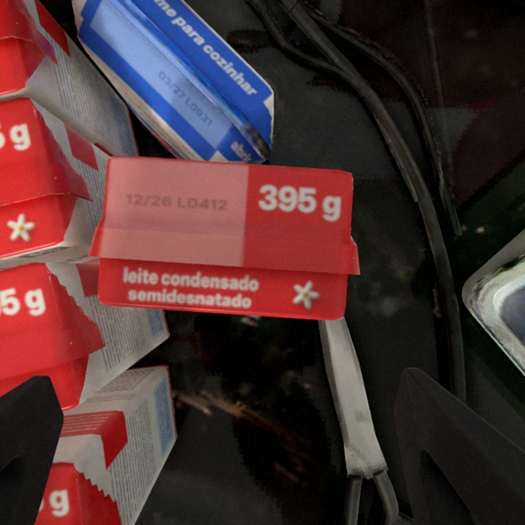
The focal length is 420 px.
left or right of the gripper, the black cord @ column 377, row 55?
right
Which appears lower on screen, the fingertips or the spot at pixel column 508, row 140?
the fingertips
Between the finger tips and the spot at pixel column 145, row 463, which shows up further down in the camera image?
the spot at pixel column 145, row 463
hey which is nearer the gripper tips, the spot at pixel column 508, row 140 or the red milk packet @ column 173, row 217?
the red milk packet @ column 173, row 217
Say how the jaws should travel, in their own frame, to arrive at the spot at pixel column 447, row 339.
10.6 centimetres to the right, 8.1 centimetres down and 10.9 centimetres forward
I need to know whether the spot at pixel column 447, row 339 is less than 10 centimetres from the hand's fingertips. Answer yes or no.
no
